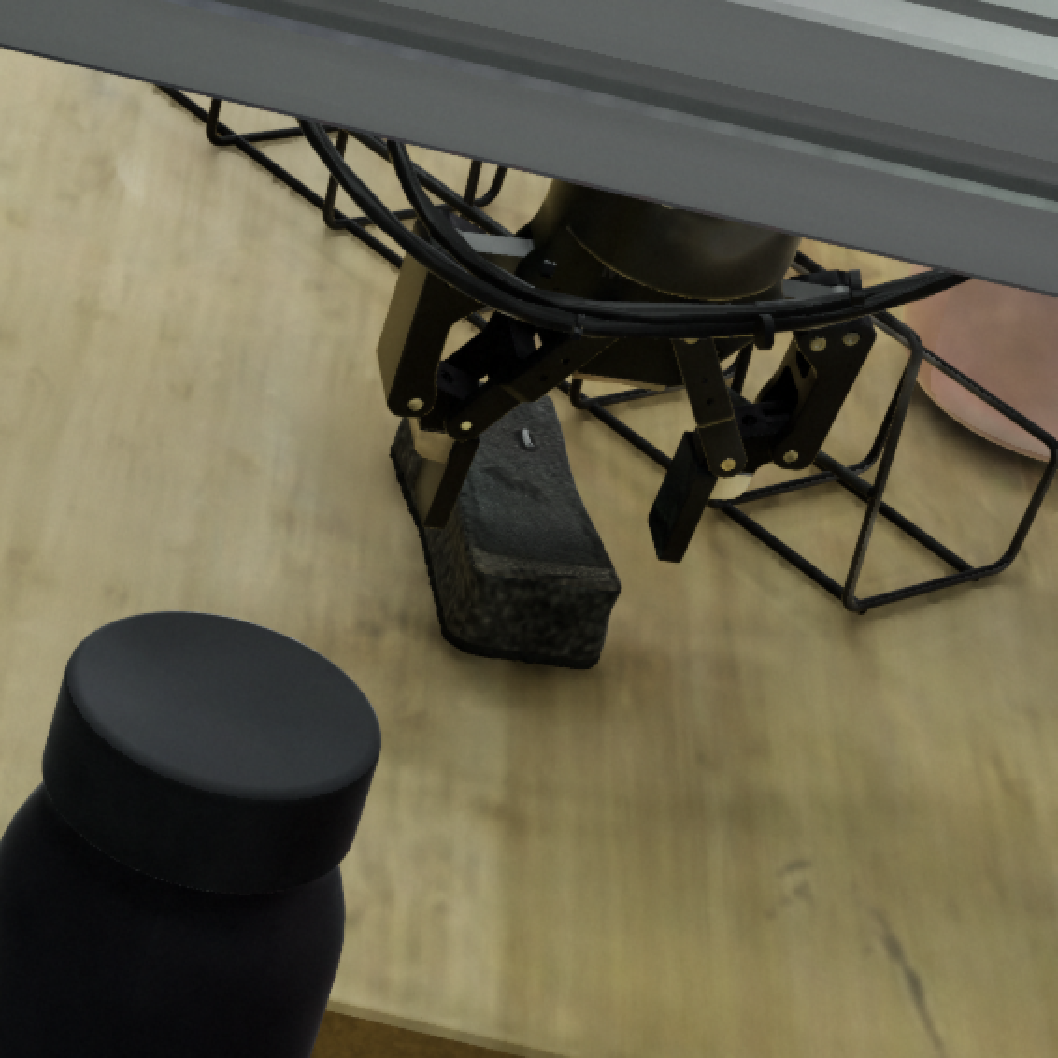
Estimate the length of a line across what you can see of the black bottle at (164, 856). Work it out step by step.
Real size ≈ 7.4 cm
Edge pixels: (12, 818), (345, 902)
Apparent size = sqrt((345 - 12)^2 + (902 - 818)^2) = 343 px
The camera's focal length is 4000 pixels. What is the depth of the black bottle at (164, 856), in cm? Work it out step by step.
Distance from the camera = focal length * real size / apparent size = 4000 * 7.4 / 343 = 86.3 cm
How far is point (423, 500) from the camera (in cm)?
123.0
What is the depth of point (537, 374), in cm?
118.4
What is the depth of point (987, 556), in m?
1.38
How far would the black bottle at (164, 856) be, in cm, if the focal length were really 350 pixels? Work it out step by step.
Distance from the camera = focal length * real size / apparent size = 350 * 7.4 / 343 = 7.6 cm
